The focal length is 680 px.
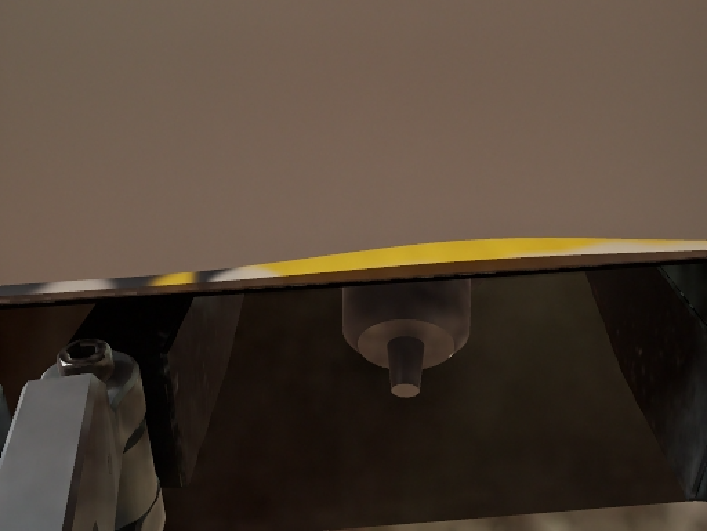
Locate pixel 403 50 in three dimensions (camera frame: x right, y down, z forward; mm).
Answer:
(6, -25, 79)

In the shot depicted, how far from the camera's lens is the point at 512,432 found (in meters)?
0.154

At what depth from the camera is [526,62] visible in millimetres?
79

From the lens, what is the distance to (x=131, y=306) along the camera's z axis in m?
0.085

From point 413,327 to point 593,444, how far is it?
0.059m

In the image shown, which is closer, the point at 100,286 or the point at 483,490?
the point at 100,286

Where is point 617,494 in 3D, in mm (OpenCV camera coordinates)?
(56, 49, 145)

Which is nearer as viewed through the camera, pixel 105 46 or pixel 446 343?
pixel 105 46

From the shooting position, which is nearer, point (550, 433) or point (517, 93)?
point (517, 93)

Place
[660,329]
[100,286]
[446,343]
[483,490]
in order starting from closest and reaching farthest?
[100,286]
[660,329]
[446,343]
[483,490]

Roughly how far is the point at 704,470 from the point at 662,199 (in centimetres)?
3.3

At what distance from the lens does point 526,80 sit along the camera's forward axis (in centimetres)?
7.8

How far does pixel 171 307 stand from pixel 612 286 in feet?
0.230

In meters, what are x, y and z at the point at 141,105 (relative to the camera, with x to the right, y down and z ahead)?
(-0.024, -0.018, 0.077)

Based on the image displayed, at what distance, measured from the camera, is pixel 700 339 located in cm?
8.1

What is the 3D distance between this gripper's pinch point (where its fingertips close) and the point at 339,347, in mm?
48

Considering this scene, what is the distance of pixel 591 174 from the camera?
75mm

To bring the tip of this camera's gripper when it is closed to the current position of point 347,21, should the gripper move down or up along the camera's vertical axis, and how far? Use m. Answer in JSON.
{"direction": "up", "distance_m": 0.019}

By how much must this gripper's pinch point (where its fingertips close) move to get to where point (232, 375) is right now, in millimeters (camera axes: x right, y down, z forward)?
(-41, 36, 29)

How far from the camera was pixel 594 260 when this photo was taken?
0.073m

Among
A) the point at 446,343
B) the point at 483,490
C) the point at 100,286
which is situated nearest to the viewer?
the point at 100,286

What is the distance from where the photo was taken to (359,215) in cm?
7.4

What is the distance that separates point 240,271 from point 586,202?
3.8 centimetres

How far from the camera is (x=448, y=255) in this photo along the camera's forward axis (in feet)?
0.235

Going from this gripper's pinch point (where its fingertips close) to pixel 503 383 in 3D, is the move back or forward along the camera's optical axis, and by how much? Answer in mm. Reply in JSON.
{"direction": "forward", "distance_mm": 27}

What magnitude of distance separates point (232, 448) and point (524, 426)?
0.066 meters

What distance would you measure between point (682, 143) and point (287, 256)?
0.046 m
